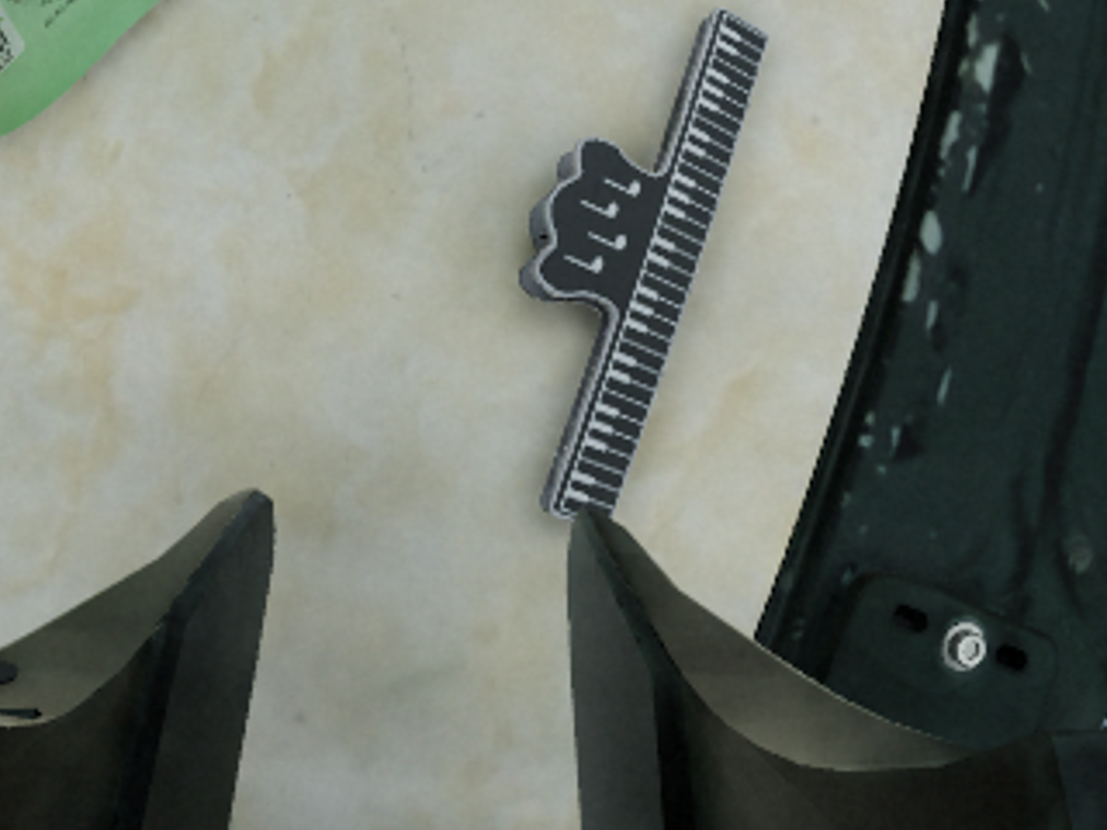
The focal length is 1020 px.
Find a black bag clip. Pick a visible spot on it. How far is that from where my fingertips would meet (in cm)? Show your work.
Where the fingertips would meet: at (420, 482), depth ≈ 14.6 cm
Black bag clip: at (648, 226), depth ≈ 25.2 cm
Ahead = object depth − fingertip depth = 25.2 − 14.6 = 10.6 cm
Right of the fingertips ≈ 5.8 cm
Down from the fingertips ≈ -7.1 cm
Straight-line distance = √(ahead² + right² + down²) = √(10.6² + 5.8² + (-7.1)²) = 14.0 cm
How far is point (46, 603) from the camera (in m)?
0.281
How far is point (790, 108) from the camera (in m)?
0.259
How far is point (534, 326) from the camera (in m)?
0.268
